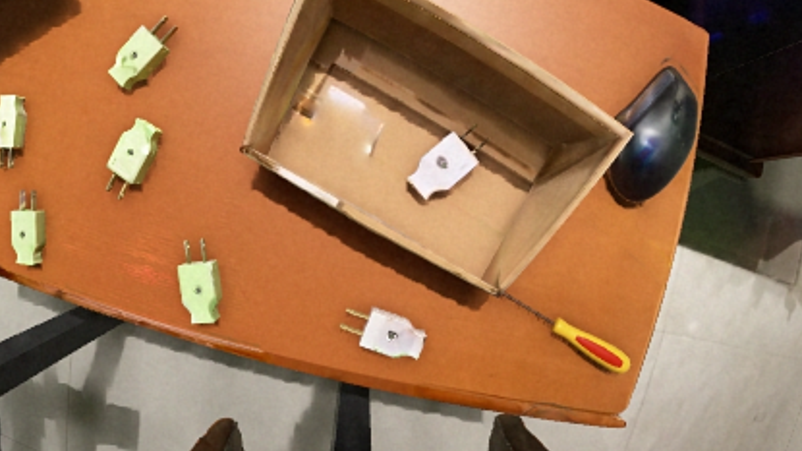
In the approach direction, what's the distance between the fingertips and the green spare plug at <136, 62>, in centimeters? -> around 28.4cm
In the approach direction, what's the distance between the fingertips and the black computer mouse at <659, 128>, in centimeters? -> around 24.3cm
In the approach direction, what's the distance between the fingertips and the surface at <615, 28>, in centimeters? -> around 30.9cm
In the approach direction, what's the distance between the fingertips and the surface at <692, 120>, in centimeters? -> around 25.2cm
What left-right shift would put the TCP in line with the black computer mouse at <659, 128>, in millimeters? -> right 222mm
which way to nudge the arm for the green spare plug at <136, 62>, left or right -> left
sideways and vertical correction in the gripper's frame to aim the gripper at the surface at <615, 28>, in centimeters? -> right 20.8cm, up 6.6cm
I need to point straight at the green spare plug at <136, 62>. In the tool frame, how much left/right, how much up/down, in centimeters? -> left 16.6cm, up 3.9cm
